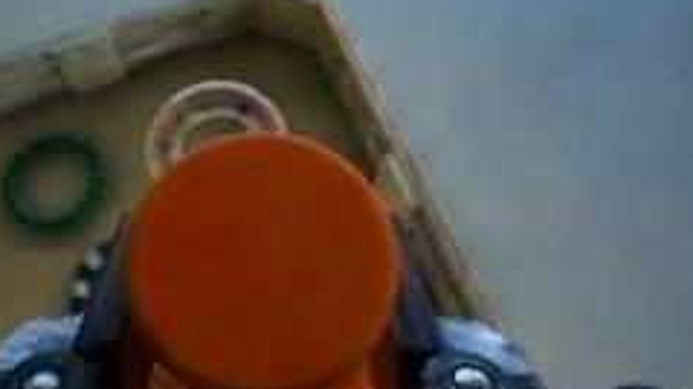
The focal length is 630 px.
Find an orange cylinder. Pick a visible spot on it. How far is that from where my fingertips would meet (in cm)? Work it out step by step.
Where the fingertips would meet: at (262, 246), depth ≈ 12.5 cm
Orange cylinder: at (297, 233), depth ≈ 8.9 cm
Forward = object depth − fingertip depth = 8.9 − 12.5 = -3.6 cm
Right of the fingertips ≈ 0.5 cm
Down from the fingertips ≈ -0.8 cm
Total distance = √(forward² + right² + down²) = √((-3.6)² + 0.5² + (-0.8)²) = 3.7 cm
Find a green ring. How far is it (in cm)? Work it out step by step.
Location: (10, 198)
Edges: (46, 233), (62, 133)
Size in pixels = √((62 − 46)² + (233 − 133)²) = 101 px
Real size ≈ 6.0 cm
Depth = focal length × real size ÷ size in pixels = 630 × 6.0 ÷ 101 = 37.4 cm
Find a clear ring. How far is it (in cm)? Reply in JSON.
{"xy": [169, 146], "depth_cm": 35.9}
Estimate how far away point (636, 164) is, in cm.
37.2
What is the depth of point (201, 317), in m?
0.084
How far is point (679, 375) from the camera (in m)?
0.325
